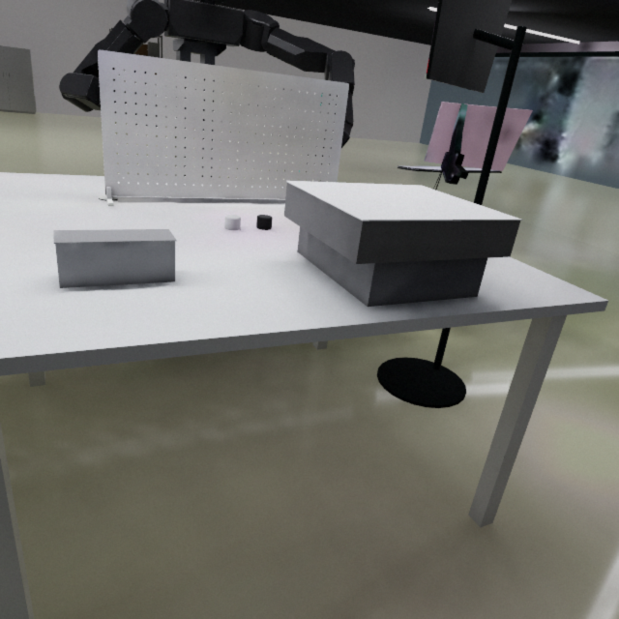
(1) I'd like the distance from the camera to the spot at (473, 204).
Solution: About 1.01m
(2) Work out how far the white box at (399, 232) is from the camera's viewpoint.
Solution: About 0.82m
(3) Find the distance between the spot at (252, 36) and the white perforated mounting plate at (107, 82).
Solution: About 0.78m
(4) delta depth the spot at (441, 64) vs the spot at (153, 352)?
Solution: About 0.92m
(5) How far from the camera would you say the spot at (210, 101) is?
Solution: About 1.38m
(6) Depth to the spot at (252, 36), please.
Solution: About 1.83m
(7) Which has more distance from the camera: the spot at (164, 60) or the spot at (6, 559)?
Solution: The spot at (164, 60)
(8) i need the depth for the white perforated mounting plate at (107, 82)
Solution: About 1.26m
